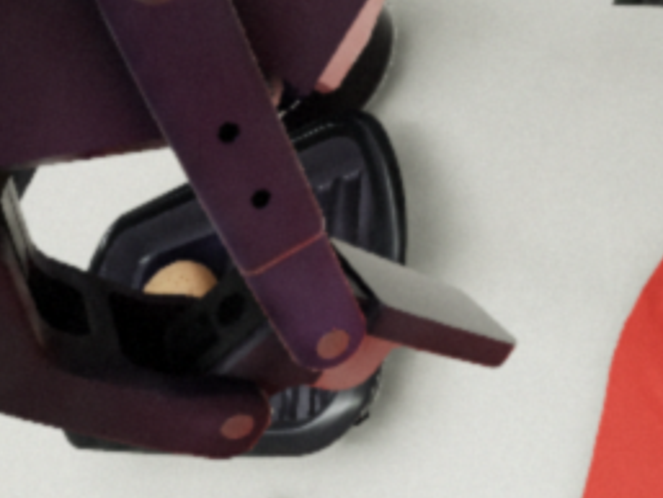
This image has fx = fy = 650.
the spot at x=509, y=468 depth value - 205 mm
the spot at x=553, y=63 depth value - 252 mm
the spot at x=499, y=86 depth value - 269 mm
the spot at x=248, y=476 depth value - 284 mm
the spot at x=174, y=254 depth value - 396 mm
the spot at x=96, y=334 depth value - 86 mm
